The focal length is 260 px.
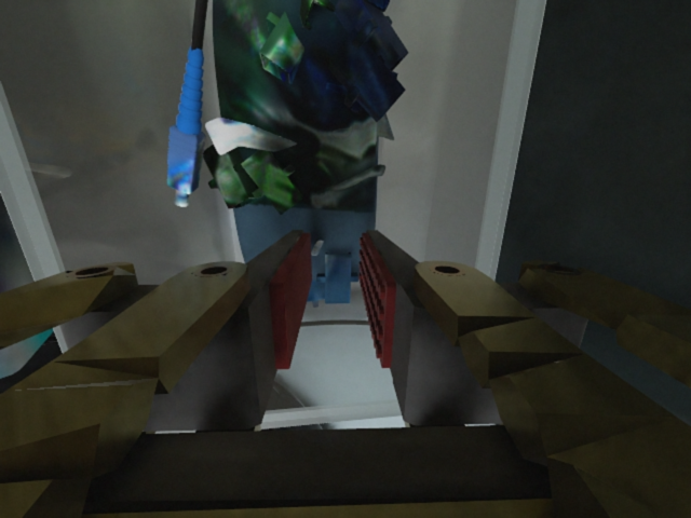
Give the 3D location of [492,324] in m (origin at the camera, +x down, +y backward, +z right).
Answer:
(0.007, -0.029, 0.017)

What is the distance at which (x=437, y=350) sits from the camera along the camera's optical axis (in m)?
0.042

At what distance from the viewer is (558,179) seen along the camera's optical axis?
6.3 cm

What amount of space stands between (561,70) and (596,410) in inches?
3.22

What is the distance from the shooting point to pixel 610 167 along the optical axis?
0.052 m

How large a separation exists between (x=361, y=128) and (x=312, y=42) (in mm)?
34

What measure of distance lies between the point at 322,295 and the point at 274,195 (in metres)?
0.057

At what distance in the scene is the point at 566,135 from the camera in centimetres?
6.2

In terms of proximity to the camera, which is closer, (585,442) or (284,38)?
(585,442)

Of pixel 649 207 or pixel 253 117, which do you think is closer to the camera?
pixel 649 207

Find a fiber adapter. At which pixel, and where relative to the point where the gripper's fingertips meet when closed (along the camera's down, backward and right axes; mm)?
(337,271), offset (6, -18, 0)

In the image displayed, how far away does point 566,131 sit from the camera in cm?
6.2

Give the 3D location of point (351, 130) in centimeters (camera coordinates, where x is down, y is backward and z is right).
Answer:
(-5.5, -10.9, 0.3)

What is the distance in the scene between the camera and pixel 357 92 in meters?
0.092

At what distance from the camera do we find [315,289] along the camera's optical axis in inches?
5.40

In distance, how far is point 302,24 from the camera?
0.291 feet

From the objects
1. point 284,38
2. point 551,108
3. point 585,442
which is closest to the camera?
point 585,442

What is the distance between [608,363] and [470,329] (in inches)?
1.88
